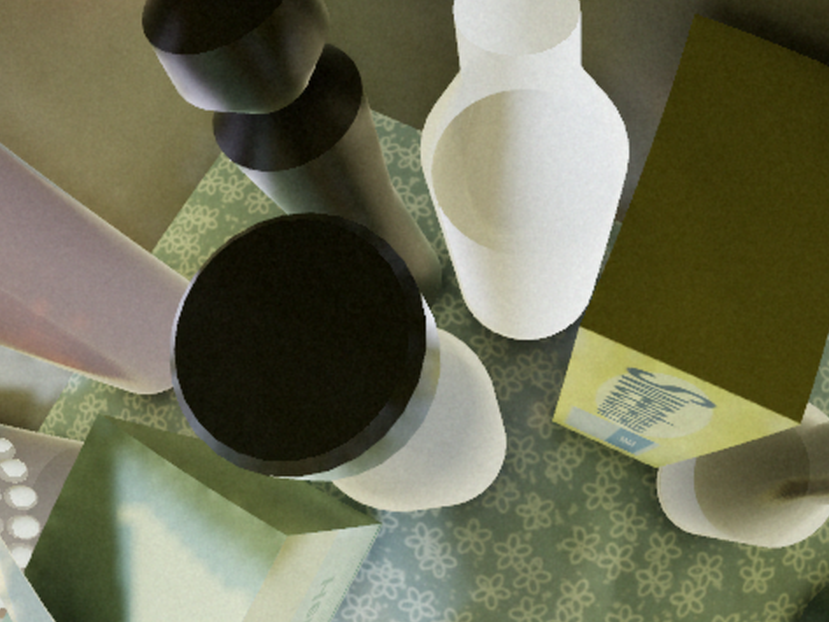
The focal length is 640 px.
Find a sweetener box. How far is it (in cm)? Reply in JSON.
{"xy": [647, 360], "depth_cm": 11.0}
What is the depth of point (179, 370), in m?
0.088
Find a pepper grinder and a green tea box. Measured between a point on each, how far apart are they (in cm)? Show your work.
Pepper grinder: at (214, 18), depth ≈ 11.1 cm
Green tea box: at (156, 614), depth ≈ 14.8 cm
Offset across the image ≈ 14.2 cm
Depth offset = 14.8 - 11.1 = 3.7 cm
Straight-line distance = √(offset across the image² + depth offset²) = √(14.2² + 3.7²) = 14.7 cm
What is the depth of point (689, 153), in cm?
11.9
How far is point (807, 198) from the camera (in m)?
0.109
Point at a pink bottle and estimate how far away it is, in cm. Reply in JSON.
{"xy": [11, 251], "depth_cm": 17.3}
